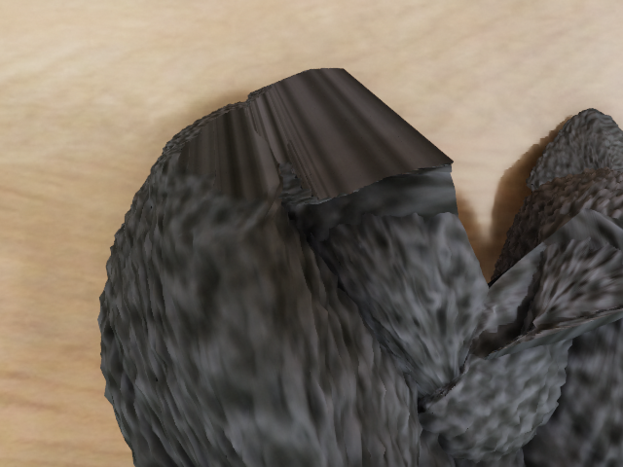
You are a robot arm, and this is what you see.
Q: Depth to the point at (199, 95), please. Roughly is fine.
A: Somewhere near 15cm.
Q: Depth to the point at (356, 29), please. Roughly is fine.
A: Somewhere near 15cm.
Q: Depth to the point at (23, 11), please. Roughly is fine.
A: Somewhere near 15cm.
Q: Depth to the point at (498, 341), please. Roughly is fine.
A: Somewhere near 7cm.
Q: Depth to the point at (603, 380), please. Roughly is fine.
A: Somewhere near 8cm.
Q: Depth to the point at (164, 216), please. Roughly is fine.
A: Somewhere near 8cm.
